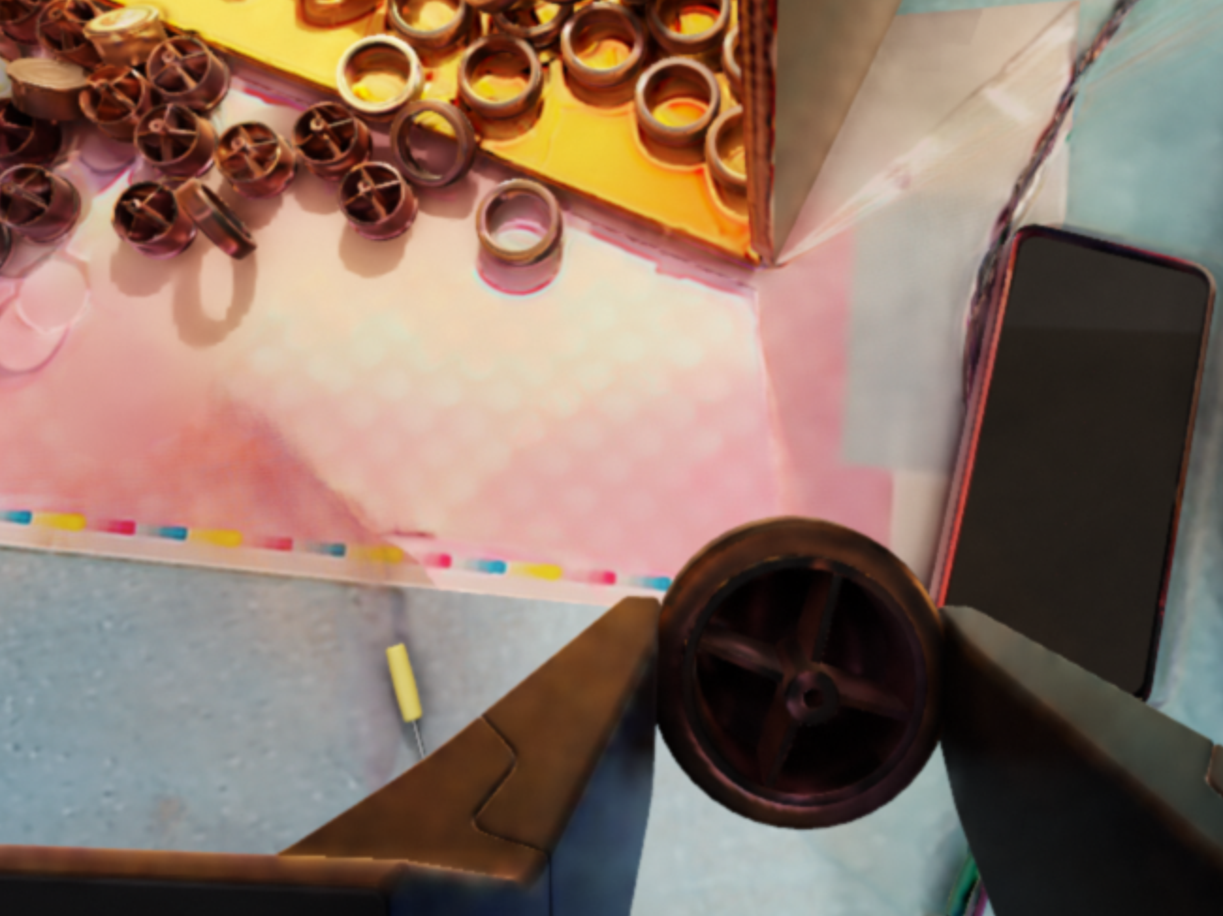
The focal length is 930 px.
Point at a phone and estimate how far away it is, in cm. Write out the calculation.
Location: (1097, 427)
Opposite edges: (963, 436), (1184, 483)
Apparent size = √((1184 − 963)² + (483 − 436)²) = 226 px
True size ≈ 7.7 cm
Distance = focal length × true size ÷ apparent size = 930 × 7.7 ÷ 226 = 31.7 cm
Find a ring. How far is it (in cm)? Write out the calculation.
Location: (350, 55)
Opposite edges: (346, 104), (411, 50)
Apparent size = √((411 − 346)² + (104 − 50)²) = 85 px
True size ≈ 3.3 cm
Distance = focal length × true size ÷ apparent size = 930 × 3.3 ÷ 85 = 36.1 cm
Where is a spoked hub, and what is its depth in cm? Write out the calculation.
Location: (785, 678)
Opposite edges: (804, 553), (804, 806)
Apparent size = 806 − 553 = 253 px
True size ≈ 2.6 cm
Distance = focal length × true size ÷ apparent size = 930 × 2.6 ÷ 253 = 9.6 cm
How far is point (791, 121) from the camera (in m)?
0.254
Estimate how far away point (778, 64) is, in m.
0.208
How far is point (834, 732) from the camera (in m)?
0.108
